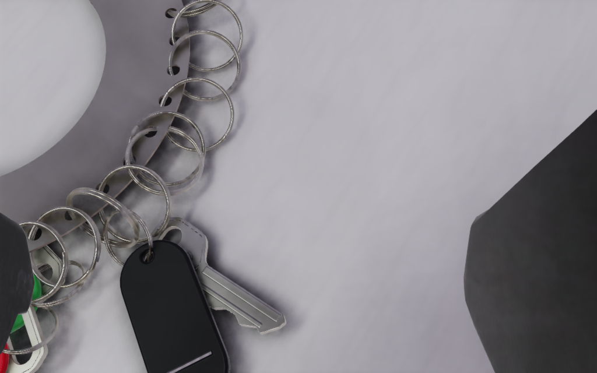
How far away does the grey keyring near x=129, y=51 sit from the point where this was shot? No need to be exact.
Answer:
22 cm
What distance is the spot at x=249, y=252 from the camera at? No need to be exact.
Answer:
20 cm
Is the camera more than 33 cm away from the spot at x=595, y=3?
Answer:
no
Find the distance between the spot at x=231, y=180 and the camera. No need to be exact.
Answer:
21 cm
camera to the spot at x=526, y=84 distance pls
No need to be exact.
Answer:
22 cm
